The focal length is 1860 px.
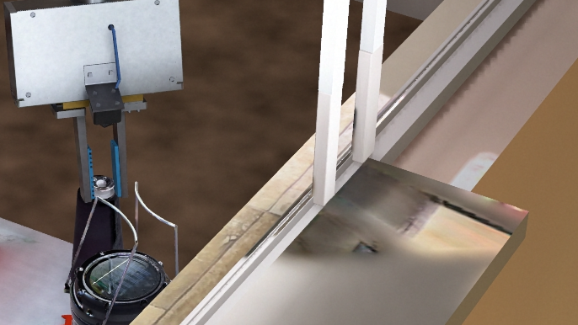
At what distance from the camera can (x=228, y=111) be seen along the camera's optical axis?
3462mm

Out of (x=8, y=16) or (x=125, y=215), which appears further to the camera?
(x=125, y=215)

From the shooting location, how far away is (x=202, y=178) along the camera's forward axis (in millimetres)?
3281

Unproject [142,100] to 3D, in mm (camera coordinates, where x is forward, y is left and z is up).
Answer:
(1598, 126, 53)

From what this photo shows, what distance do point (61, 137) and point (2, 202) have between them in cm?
22.1

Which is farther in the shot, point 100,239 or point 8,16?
point 100,239

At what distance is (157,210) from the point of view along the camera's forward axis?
3.195m

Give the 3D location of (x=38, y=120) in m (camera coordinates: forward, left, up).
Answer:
(3.407, 0.460, 0.077)

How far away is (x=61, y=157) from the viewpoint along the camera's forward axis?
331.2 cm

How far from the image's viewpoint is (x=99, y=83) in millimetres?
1571

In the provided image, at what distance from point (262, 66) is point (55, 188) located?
1.827 ft

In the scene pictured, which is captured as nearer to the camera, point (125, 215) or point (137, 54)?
point (137, 54)

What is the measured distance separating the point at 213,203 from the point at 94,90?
5.453 ft

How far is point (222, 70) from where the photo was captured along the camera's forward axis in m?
3.580

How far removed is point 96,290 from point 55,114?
16.9cm

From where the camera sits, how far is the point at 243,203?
10.579 feet

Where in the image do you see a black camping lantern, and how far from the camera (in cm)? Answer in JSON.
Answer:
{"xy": [104, 297], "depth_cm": 149.1}

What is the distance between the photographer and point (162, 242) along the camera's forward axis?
312.1 cm
